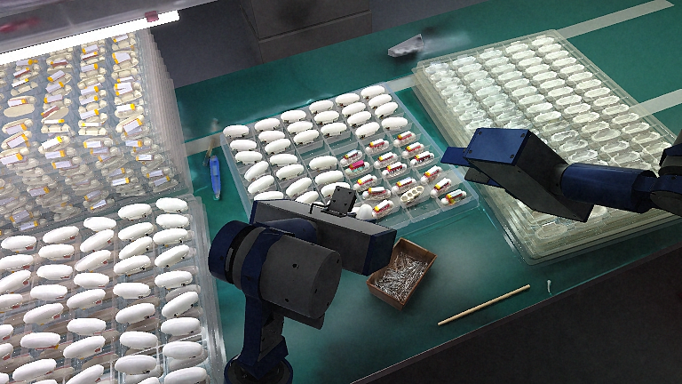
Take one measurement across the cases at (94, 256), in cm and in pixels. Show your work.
True size ≈ 17.6 cm
Endpoints: (84, 309), (103, 217)
Size in pixels = sqrt((103 - 84)^2 + (309 - 217)^2) = 94 px
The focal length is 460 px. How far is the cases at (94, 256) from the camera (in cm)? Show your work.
Distance from the camera = focal length * true size / size in pixels = 460 * 17.6 / 94 = 86.1 cm
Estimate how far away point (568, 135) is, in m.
0.964
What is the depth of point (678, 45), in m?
1.255
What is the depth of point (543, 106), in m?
1.022
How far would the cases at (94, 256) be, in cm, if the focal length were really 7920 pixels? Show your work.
Distance from the camera = focal length * true size / size in pixels = 7920 * 17.6 / 94 = 1482.9 cm
